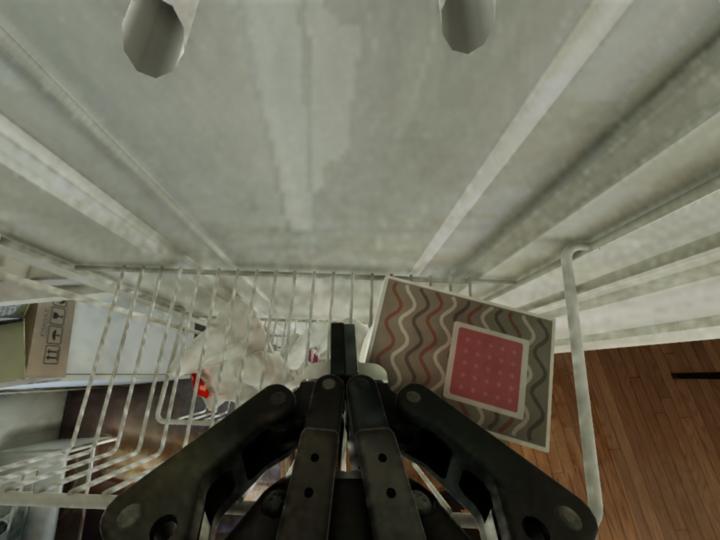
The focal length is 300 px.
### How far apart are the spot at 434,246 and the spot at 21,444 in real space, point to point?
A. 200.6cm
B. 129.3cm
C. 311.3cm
A

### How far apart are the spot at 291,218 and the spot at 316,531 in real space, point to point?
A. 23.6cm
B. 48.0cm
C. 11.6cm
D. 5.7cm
C

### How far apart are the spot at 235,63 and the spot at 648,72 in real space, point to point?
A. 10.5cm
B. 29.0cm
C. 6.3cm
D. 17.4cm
A

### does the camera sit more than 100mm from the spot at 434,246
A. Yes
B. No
A

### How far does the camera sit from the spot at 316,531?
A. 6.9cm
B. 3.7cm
A

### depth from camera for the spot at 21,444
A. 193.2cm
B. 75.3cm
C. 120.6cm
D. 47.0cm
C

